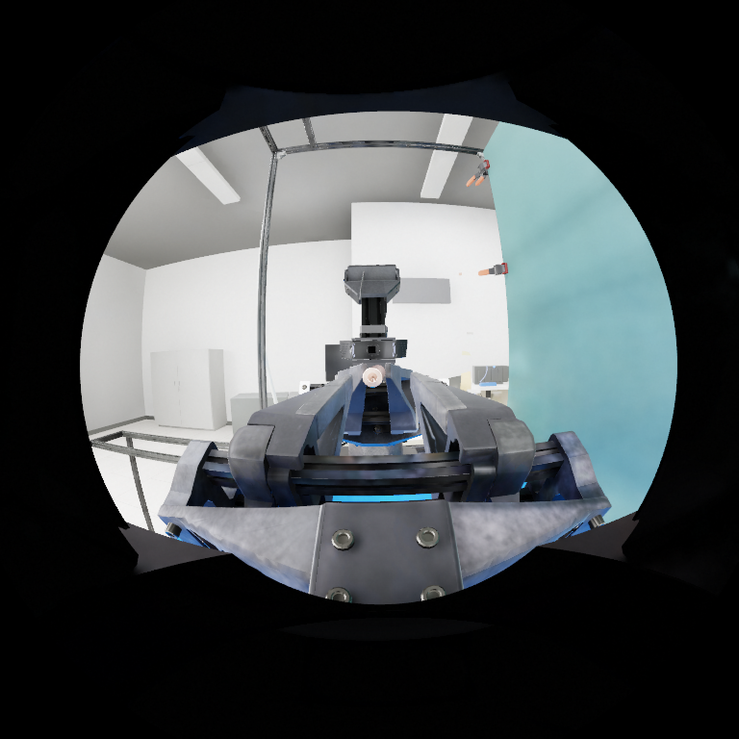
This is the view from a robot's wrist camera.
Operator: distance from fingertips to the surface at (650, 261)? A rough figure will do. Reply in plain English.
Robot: The distance separating the surface at (650, 261) from the fingertips is 17 inches.
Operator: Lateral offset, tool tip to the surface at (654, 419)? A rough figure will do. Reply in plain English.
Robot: The arm's lateral step to align the jaws with the surface at (654, 419) is 16 inches right.
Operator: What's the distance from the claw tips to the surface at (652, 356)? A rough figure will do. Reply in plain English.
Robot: The distance separating the surface at (652, 356) from the fingertips is 16 inches.
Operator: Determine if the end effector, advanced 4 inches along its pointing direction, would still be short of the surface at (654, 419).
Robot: no
